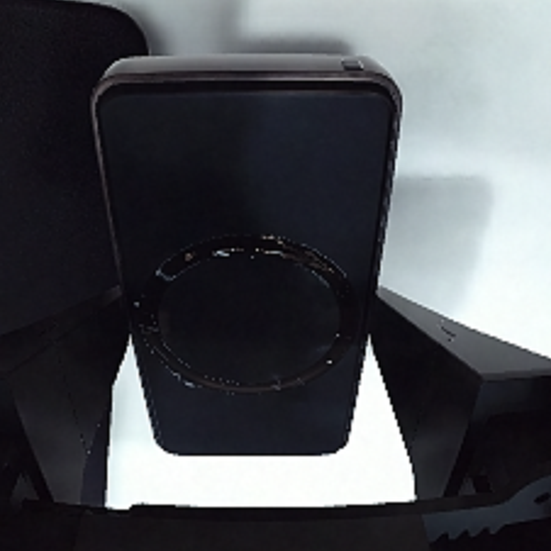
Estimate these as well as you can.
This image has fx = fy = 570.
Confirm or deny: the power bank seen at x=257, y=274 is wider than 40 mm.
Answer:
Yes.
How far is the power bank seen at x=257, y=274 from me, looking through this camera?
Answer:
145 mm.
